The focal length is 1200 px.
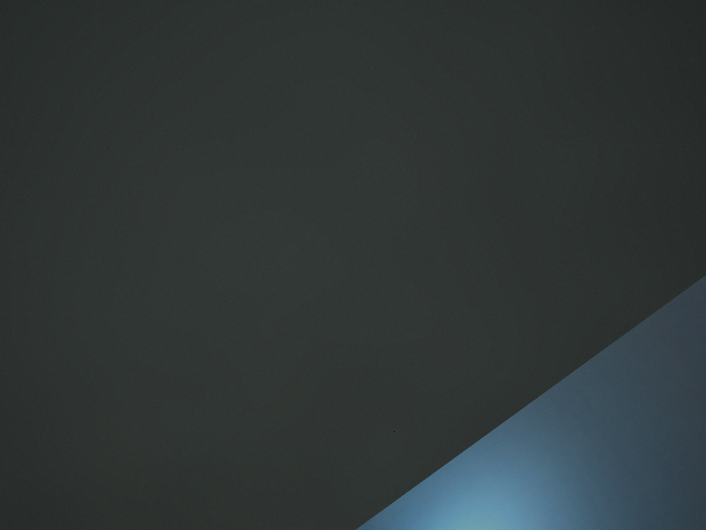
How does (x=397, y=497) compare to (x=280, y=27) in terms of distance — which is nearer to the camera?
(x=280, y=27)

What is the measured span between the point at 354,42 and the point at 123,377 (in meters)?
0.434

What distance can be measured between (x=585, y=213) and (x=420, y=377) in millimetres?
254

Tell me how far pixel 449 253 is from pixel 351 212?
0.115 metres

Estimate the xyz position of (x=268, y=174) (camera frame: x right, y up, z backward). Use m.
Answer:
(-0.087, 0.092, -1.232)

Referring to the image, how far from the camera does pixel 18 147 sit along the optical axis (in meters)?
1.202

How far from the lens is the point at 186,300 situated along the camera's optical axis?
4.160ft

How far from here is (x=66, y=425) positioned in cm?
130.3

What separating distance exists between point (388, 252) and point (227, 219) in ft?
0.567

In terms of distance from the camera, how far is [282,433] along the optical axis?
1.332 m

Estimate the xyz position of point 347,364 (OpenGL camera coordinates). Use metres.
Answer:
(-0.006, -0.109, -1.310)

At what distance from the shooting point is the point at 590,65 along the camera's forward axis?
4.013 feet

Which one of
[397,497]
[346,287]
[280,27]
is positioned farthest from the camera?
[397,497]

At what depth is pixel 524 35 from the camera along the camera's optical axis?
1207mm

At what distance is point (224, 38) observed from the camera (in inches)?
46.62

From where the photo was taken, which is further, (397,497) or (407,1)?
(397,497)

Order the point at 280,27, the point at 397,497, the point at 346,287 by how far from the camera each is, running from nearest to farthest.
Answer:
the point at 280,27 < the point at 346,287 < the point at 397,497

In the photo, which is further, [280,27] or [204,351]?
[204,351]

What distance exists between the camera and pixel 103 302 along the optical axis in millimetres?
1261

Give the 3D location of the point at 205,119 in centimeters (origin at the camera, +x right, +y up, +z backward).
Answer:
(-14.9, 14.7, -120.8)

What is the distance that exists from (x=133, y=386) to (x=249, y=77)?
1.177ft

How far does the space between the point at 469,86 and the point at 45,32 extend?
422 millimetres

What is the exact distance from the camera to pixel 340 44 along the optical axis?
1.195m
